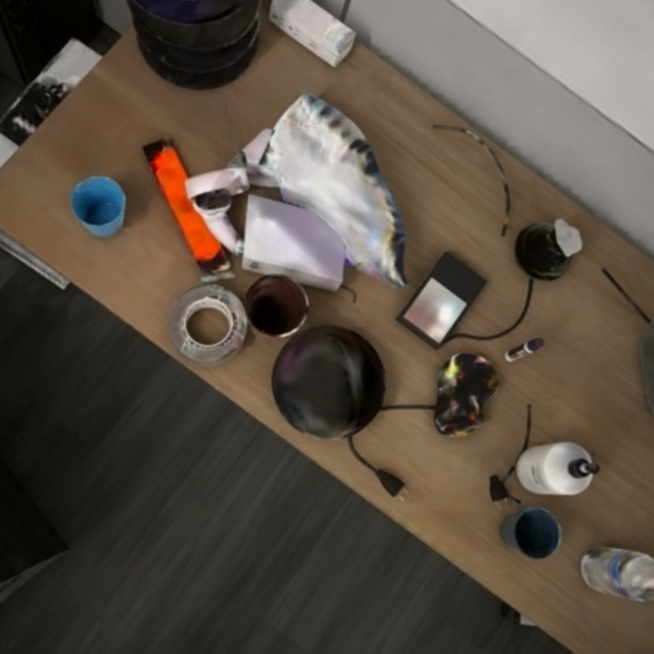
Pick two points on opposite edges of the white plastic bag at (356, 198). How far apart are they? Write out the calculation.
Actual span ~ 27.5 cm
Edges: (277, 121), (404, 246)
Span in pixels = sqrt((404 - 277)**2 + (246 - 121)**2) = 178 px
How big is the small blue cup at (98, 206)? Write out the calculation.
Actual span ~ 9.1 cm
Edges: (98, 176), (98, 236)
Span in pixels = 236 - 176 = 60 px
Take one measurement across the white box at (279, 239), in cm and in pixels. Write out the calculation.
Actual span ~ 15.4 cm
Edges: (244, 231), (343, 255)
Span in pixels = sqrt((343 - 244)**2 + (255 - 231)**2) = 102 px
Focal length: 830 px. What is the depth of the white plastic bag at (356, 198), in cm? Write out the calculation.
Depth = focal length * actual span / span in pixels = 830 * 27.5 / 178 = 128.2 cm
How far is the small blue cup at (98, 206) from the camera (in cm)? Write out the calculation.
Depth = focal length * actual span / span in pixels = 830 * 9.1 / 60 = 125.9 cm
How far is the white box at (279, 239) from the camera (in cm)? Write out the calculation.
Depth = focal length * actual span / span in pixels = 830 * 15.4 / 102 = 125.3 cm
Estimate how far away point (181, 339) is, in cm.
121.7
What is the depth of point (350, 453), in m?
1.27
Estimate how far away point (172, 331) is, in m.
1.22
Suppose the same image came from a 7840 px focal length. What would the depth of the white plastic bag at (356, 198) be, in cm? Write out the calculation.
Depth = focal length * actual span / span in pixels = 7840 * 27.5 / 178 = 1211.2 cm
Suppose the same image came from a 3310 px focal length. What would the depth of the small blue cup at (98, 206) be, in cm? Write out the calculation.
Depth = focal length * actual span / span in pixels = 3310 * 9.1 / 60 = 502.0 cm
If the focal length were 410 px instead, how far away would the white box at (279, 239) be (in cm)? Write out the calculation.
Depth = focal length * actual span / span in pixels = 410 * 15.4 / 102 = 61.9 cm
